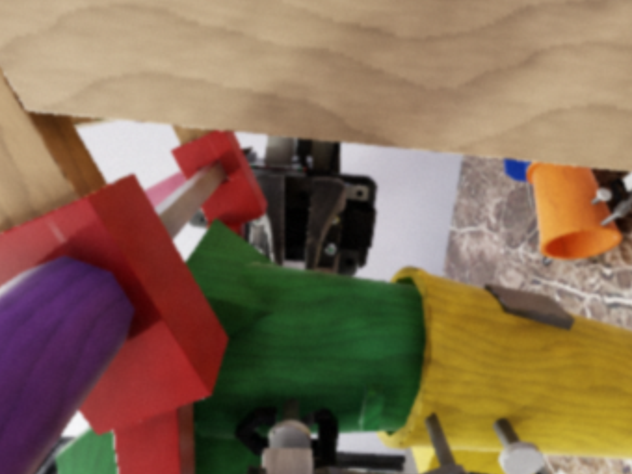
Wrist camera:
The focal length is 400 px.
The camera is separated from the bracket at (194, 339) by 0.071 m.
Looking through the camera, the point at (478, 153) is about 0.061 m away.
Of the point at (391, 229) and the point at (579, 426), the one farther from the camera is the point at (391, 229).
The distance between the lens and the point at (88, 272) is 0.058 m.
